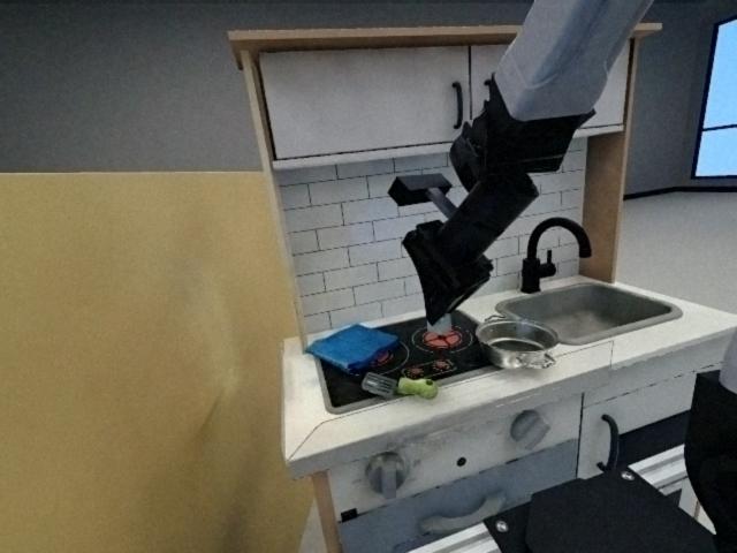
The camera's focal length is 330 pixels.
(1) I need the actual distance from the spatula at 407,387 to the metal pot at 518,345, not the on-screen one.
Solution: About 19.0 centimeters apart.
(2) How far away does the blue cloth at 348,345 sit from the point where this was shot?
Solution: Estimated at 51.7 centimeters.
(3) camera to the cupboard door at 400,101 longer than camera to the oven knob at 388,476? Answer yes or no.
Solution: yes
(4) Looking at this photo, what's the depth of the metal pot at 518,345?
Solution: It's roughly 47.4 centimeters from the lens.
